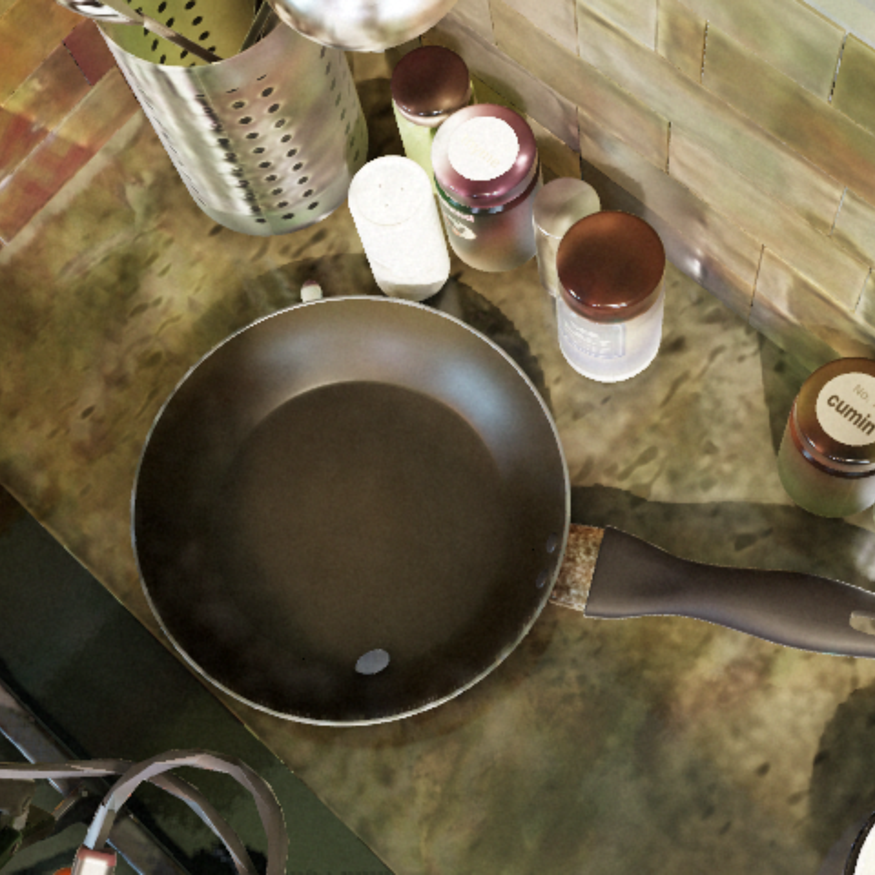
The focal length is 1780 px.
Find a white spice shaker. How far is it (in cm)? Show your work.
Location: (396, 214)
Endpoints: (361, 239), (439, 219)
Span in pixels = sqrt((439 - 361)^2 + (239 - 219)^2) = 81 px
Real span: about 3.7 cm
Distance from the camera = focal length * real span / span in pixels = 1780 * 3.7 / 81 = 81.3 cm
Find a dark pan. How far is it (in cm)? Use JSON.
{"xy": [287, 520], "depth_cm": 85.0}
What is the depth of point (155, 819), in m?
0.82
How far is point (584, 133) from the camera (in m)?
0.80
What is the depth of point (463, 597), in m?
0.82
